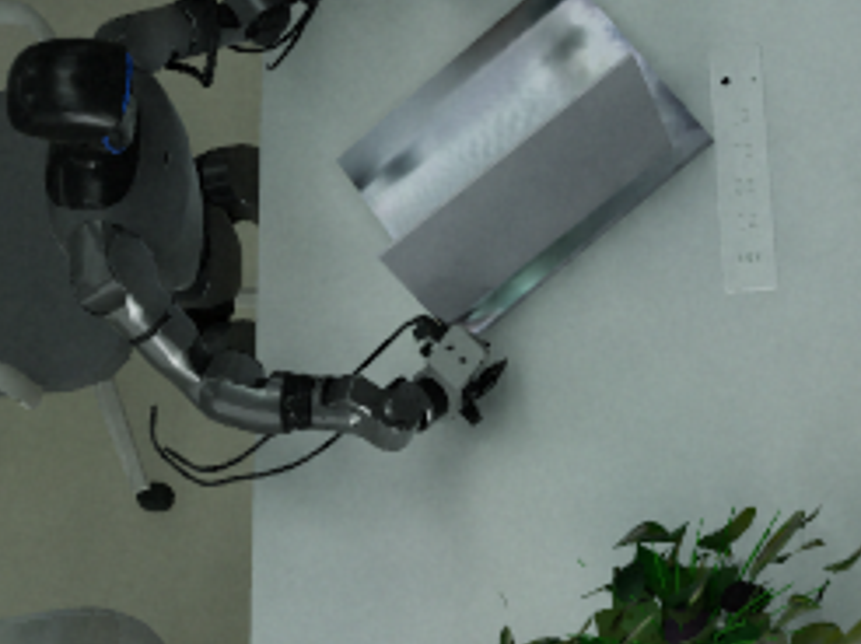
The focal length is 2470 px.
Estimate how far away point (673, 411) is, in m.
2.718
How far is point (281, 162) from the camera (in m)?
3.037
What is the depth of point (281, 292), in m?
2.967
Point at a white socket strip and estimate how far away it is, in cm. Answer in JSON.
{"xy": [733, 85], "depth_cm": 283.7}
